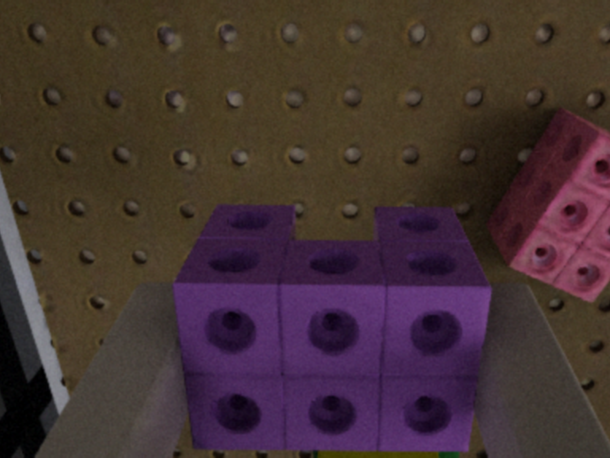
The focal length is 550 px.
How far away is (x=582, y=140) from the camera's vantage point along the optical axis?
19.5 cm

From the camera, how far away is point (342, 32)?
0.718ft

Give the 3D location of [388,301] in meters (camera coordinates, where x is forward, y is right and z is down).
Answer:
(0.102, 0.016, 0.013)

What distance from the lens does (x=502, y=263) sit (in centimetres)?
25.6

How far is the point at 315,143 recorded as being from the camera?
0.784 ft

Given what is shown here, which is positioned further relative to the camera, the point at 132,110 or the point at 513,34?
the point at 132,110

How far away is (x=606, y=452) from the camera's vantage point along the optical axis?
7.9 cm

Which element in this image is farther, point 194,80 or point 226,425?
point 194,80

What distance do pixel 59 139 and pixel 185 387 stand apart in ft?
0.567

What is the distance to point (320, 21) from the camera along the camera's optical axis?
0.218m

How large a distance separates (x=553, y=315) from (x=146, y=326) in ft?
0.720

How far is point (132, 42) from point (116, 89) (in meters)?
0.021

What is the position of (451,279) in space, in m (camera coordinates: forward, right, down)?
(0.102, 0.028, 0.009)

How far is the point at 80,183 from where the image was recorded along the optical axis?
0.838 ft

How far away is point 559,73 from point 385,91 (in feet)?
0.235

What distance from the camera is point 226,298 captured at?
103 millimetres

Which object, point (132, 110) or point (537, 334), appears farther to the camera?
point (132, 110)
